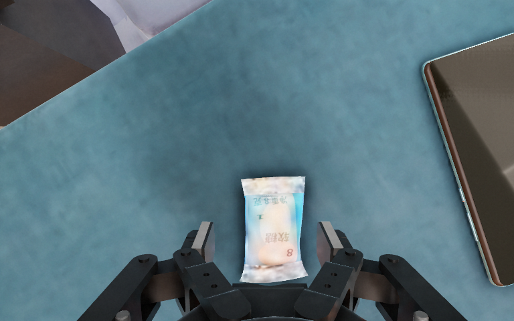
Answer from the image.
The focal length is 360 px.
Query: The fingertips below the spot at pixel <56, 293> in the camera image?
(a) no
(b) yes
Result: a
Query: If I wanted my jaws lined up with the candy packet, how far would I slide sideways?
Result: 0.8cm to the right.
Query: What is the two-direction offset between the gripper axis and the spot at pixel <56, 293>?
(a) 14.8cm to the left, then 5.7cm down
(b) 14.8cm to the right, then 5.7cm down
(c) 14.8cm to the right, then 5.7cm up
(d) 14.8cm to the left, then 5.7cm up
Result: a
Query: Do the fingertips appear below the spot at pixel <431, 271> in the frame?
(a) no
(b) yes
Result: a
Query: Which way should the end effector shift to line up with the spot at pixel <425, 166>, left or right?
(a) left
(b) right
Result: b
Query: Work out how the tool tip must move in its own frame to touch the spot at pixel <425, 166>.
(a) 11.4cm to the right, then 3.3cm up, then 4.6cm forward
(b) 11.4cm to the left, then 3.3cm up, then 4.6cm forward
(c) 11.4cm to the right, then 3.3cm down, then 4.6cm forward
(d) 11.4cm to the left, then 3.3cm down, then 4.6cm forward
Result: a
